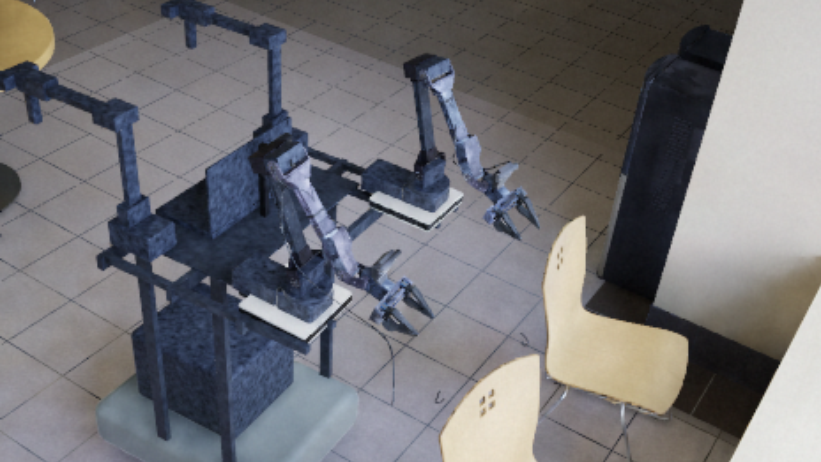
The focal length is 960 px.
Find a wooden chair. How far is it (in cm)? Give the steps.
Position in the image: (659, 377)
Edge pixels: (545, 363), (686, 369)
Span in pixels = √((686 − 545)² + (369 − 363)²) = 141 px
Physical span ≈ 48.7 cm
Distance = focal length × physical span / span in pixels = 960 × 48.7 / 141 = 331.6 cm
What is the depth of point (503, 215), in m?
2.540
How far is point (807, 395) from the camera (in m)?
2.715
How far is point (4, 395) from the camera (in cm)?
339.0
